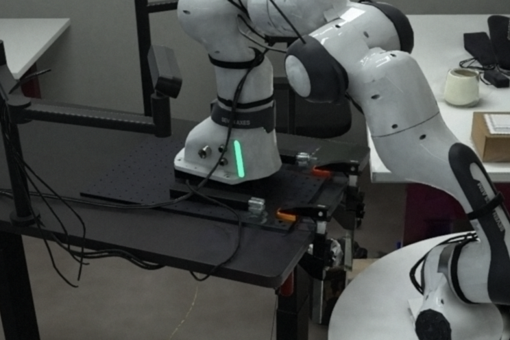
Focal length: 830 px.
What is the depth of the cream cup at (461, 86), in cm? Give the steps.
True size ≈ 10.3 cm
Endpoints: (445, 86), (479, 88)
Size in pixels = √((479 - 445)² + (88 - 86)²) = 34 px
Depth = focal length · true size / size in pixels = 830 · 10.3 / 34 = 251.4 cm
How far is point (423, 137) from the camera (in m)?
1.230
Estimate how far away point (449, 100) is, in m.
2.670
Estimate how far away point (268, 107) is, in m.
1.632
